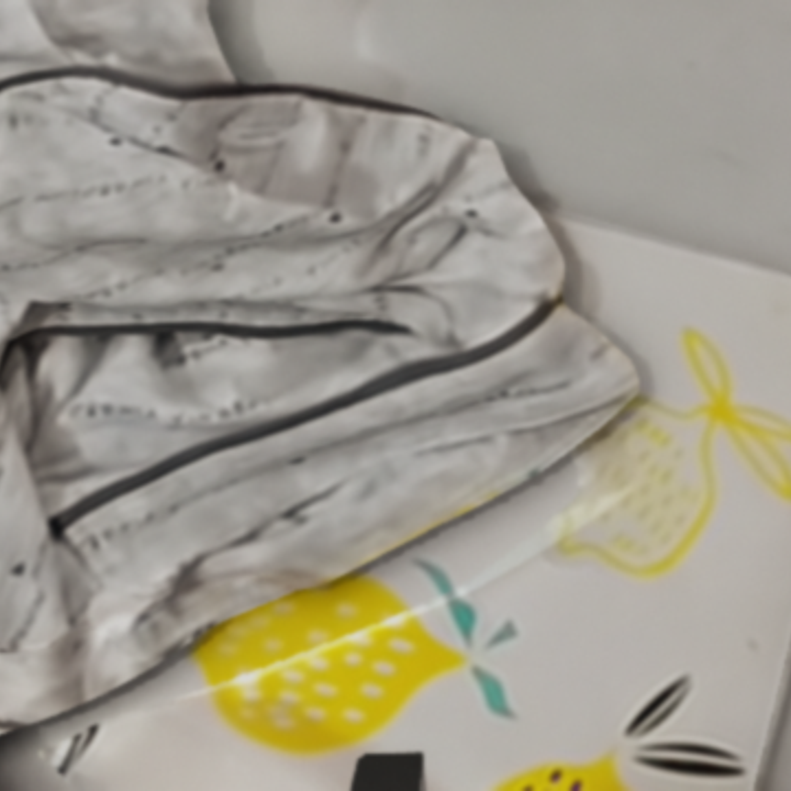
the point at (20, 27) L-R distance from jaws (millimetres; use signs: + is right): -130
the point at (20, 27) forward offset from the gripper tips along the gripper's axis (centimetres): 23
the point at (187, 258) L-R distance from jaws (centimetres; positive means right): -9
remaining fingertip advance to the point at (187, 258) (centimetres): 18
